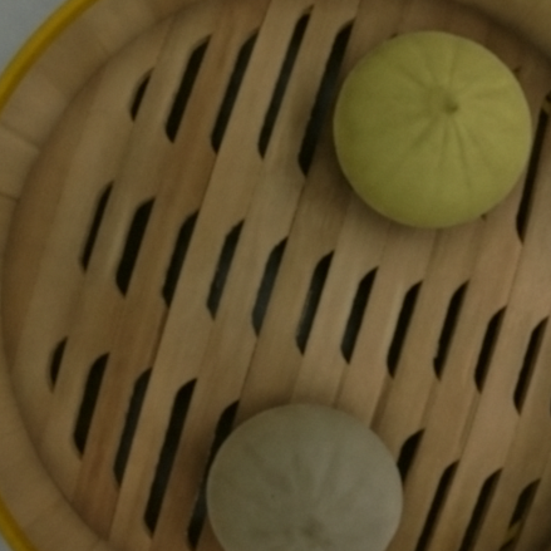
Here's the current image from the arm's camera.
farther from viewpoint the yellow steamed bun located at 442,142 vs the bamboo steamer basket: the bamboo steamer basket
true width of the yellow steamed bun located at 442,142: 5.2cm
